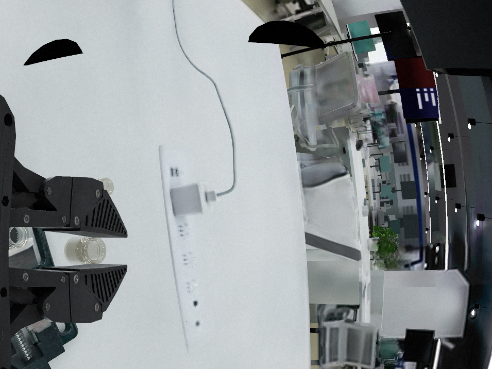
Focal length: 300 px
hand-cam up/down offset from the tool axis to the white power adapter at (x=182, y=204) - up by 63 millimeters
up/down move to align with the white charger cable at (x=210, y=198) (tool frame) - up by 68 millimeters
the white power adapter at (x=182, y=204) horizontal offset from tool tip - right by 17 millimeters
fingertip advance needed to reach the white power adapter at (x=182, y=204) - 195 millimeters
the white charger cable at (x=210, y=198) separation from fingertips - 202 millimeters
